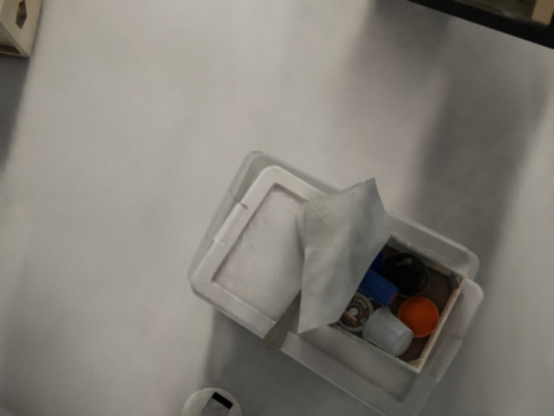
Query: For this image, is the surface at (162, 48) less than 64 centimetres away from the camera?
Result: nope
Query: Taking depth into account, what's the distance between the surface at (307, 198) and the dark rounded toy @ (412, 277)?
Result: 17.8 centimetres
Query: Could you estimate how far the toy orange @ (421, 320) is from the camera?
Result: 98.8 centimetres
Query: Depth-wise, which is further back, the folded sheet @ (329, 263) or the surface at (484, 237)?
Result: the surface at (484, 237)
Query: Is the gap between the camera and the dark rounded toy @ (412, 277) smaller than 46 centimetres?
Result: nope
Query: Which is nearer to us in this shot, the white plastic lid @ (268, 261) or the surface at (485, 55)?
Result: the white plastic lid @ (268, 261)
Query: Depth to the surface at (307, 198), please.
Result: 107.4 centimetres
